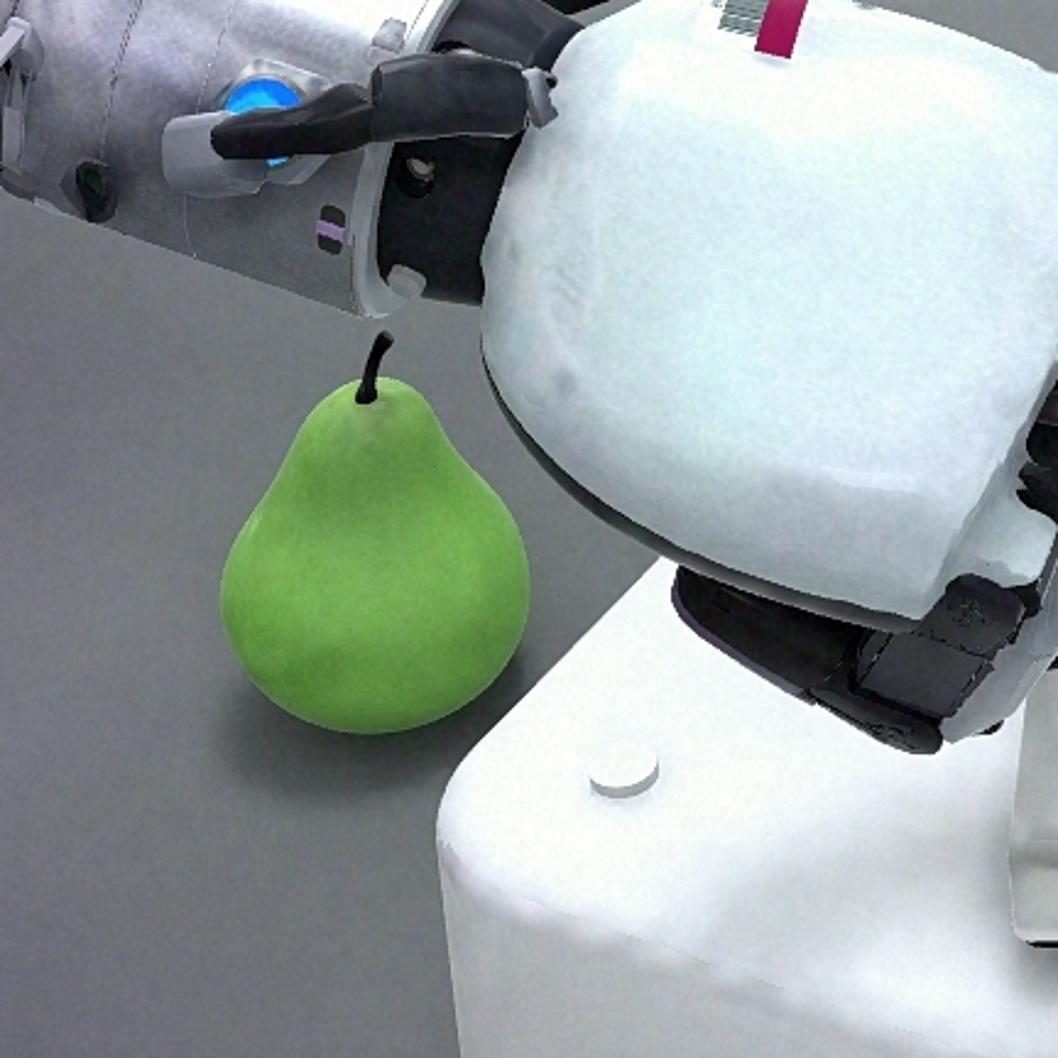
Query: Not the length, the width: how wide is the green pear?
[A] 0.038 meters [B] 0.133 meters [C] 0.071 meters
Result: [C]
